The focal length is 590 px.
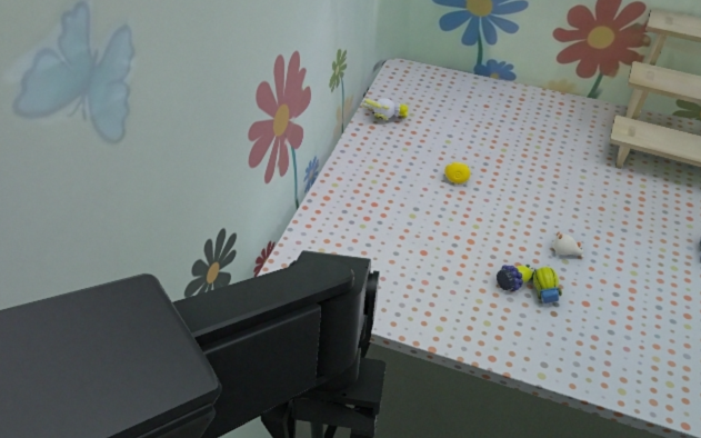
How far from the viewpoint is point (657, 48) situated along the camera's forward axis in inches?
36.12

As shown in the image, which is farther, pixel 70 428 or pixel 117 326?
pixel 117 326

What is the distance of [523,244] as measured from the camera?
817 mm

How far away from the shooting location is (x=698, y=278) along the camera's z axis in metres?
0.780

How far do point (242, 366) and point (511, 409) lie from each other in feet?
4.050

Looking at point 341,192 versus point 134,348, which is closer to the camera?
point 134,348

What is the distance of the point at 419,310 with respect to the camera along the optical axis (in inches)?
29.05

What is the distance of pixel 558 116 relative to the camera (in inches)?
40.26

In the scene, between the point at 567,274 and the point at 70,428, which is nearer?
the point at 70,428

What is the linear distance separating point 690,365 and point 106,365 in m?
0.666

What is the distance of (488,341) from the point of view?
708mm

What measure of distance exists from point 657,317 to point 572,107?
441 mm

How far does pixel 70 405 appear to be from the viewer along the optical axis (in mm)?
253

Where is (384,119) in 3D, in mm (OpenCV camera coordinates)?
(58, -168, 1004)

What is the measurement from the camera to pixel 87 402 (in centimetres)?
25.7

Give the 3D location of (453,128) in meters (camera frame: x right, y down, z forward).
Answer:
(0.173, -0.152, 0.994)

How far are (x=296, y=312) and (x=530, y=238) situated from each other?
1.735 ft
